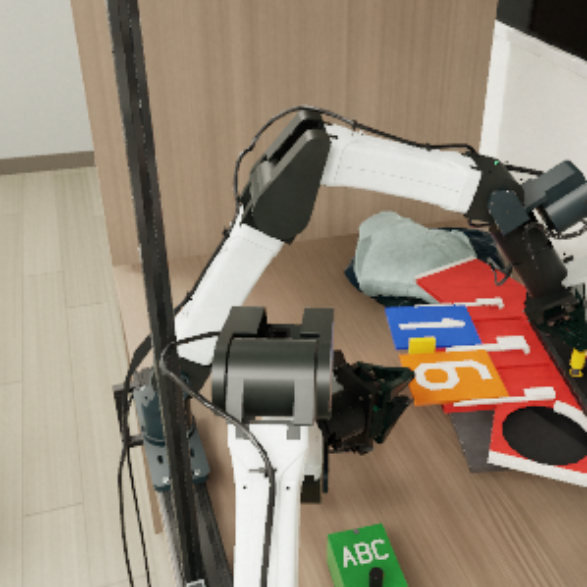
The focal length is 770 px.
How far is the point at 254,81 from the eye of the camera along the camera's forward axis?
1.404 m

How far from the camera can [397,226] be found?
4.816ft

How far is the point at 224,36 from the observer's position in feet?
4.433

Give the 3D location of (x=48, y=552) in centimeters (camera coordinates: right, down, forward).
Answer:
(-57.4, 61.3, 187.0)

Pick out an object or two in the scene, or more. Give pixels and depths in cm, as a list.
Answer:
- letter box [370, 568]: 83.0 cm
- blue plate [421, 324]: 110.7 cm
- board [552, 440]: 90.5 cm

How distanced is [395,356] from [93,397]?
1.369 meters

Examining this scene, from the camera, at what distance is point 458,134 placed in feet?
5.164

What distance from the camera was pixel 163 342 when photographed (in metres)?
0.675

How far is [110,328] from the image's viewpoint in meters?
2.678

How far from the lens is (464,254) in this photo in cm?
138.4

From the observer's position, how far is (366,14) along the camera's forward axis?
1.397 meters

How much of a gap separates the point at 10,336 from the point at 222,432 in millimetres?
1760

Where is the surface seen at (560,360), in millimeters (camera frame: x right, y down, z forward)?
(365, 91, 1017)
